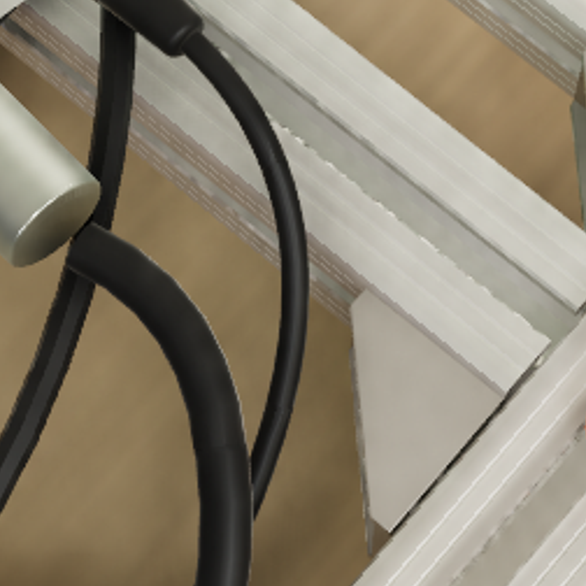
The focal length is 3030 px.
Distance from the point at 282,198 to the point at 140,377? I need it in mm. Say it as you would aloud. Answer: seventy-four millimetres
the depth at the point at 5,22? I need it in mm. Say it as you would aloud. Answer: six hundred forty-nine millimetres
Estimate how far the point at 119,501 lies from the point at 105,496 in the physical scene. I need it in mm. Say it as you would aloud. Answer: three millimetres
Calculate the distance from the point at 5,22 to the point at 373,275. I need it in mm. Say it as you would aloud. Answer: one hundred four millimetres
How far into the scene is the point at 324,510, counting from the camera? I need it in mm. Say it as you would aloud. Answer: six hundred twenty-eight millimetres
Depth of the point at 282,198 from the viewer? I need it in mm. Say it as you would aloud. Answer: five hundred eighty-one millimetres
